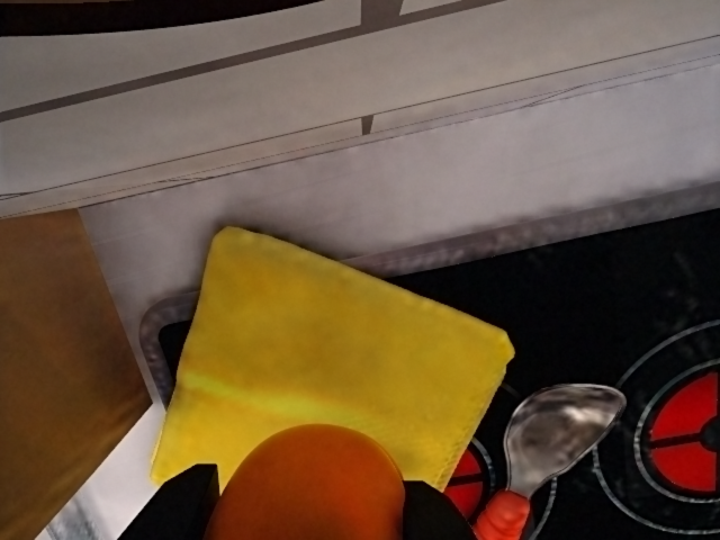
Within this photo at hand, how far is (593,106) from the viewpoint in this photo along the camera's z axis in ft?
0.402

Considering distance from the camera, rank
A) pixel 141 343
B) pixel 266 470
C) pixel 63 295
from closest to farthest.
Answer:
pixel 266 470 < pixel 63 295 < pixel 141 343

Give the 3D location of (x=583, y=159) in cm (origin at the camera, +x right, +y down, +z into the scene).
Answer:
(7.0, -3.5, 12.7)

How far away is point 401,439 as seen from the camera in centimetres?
14.0

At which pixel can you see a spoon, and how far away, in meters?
(536, 424), 0.144 meters

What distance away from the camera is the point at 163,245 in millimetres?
134

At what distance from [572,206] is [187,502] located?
13.3 cm

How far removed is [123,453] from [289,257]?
0.105 metres

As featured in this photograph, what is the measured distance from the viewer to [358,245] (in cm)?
13.4

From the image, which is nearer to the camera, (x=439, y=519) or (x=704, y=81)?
(x=439, y=519)

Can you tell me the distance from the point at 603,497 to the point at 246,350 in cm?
14.5

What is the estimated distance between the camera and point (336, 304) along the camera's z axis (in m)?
0.130

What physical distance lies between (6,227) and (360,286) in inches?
3.77

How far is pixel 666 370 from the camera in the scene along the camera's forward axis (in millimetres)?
141

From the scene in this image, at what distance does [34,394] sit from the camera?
0.335 feet

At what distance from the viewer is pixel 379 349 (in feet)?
0.436

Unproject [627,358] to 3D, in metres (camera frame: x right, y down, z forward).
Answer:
(0.092, 0.030, 0.139)

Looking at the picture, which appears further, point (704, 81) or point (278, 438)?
point (704, 81)
